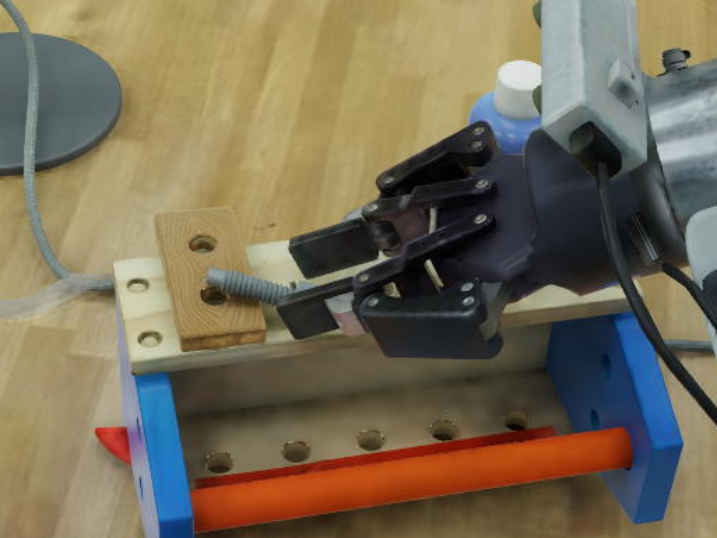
Would you say the brown wooden strip at x=239, y=330 or the grey power cord at x=45, y=252 is farther from the camera? Reply in plain English.
=> the grey power cord
Could you estimate how far the bolt at x=252, y=284 is from the camera? Give it in millimetres. Reply in plain English.
=> About 774 mm from the camera.
Can you see whether point x=492, y=118 or point x=44, y=112 is farther from the camera? Reply in plain English.
=> My answer is point x=44, y=112.
